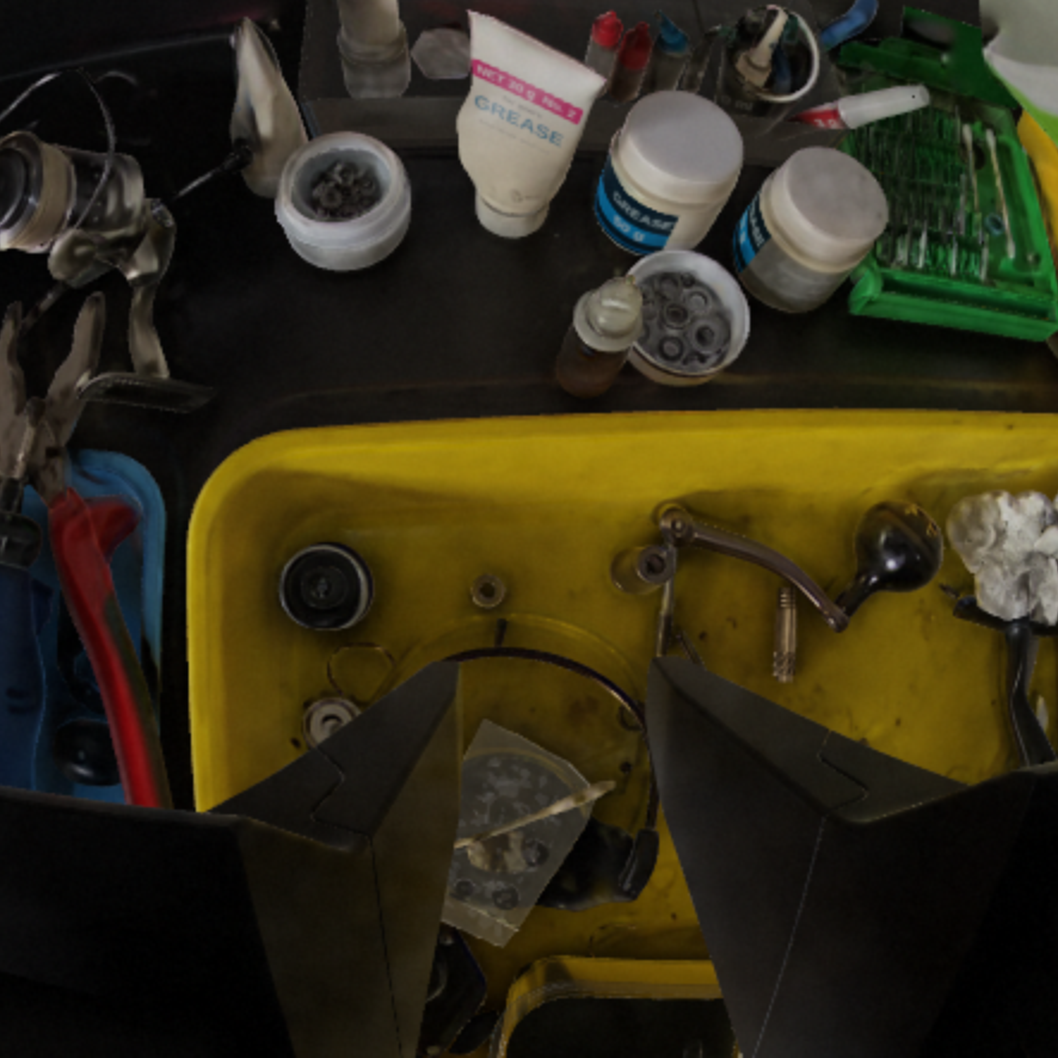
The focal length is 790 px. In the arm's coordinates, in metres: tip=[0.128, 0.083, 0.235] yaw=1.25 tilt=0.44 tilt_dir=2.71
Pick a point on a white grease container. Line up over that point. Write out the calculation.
White grease container: at (646, 235)
Going straight down, the gripper lands at: (496, 664)
Gap right in the image ≈ 0.056 m
Gap up in the image ≈ 0.152 m
Image right, in the arm's axes = (cos(yaw), sin(yaw)) = (cos(1.25), sin(1.25)) = (0.315, 0.949)
Image up, in the arm's axes = (-sin(yaw), cos(yaw)) = (-0.949, 0.315)
Move = gap right × image right + gap up × image up = 0.056 × (0.315, 0.949) + 0.152 × (-0.949, 0.315) = (-0.127, 0.101) m
Goal = tip + move = (0.128, 0.083) + (-0.127, 0.101) = (0.001, 0.184) m
Distance to move = √((-0.127)² + 0.101²) = 0.162 m
Lined up already (within 0.02 m)? 0.162 ≥ 0.02, so no
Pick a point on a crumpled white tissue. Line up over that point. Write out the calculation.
Crumpled white tissue: at (997, 555)
Going straight down, the gripper lands at: (496, 664)
Gap right in the image ≈ 0.185 m
Gap up in the image ≈ 0.031 m
Image right, in the arm's axes = (cos(yaw), sin(yaw)) = (cos(1.25), sin(1.25)) = (0.315, 0.949)
Image up, in the arm's axes = (-sin(yaw), cos(yaw)) = (-0.949, 0.315)
Move = gap right × image right + gap up × image up = 0.185 × (0.315, 0.949) + 0.031 × (-0.949, 0.315) = (0.029, 0.185) m
Goal = tip + move = (0.128, 0.083) + (0.029, 0.185) = (0.157, 0.268) m
Distance to move = √(0.029² + 0.185²) = 0.187 m
Lined up already (within 0.02 m)? 0.187 ≥ 0.02, so no
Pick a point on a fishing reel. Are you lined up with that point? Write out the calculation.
Fishing reel: at (53, 206)
Going straight down, the gripper lands at: (496, 664)
Gap right in the image ≈ -0.141 m
Gap up in the image ≈ 0.135 m
Image right, in the arm's axes = (cos(yaw), sin(yaw)) = (cos(1.25), sin(1.25)) = (0.315, 0.949)
Image up, in the arm's axes = (-sin(yaw), cos(yaw)) = (-0.949, 0.315)
Move = gap right × image right + gap up × image up = -0.141 × (0.315, 0.949) + 0.135 × (-0.949, 0.315) = (-0.173, -0.091) m
Goal = tip + move = (0.128, 0.083) + (-0.173, -0.091) = (-0.045, -0.008) m
Distance to move = √((-0.173)² + (-0.091)²) = 0.195 m
Lined up (within 0.02 m)? 0.195 ≥ 0.02, so no
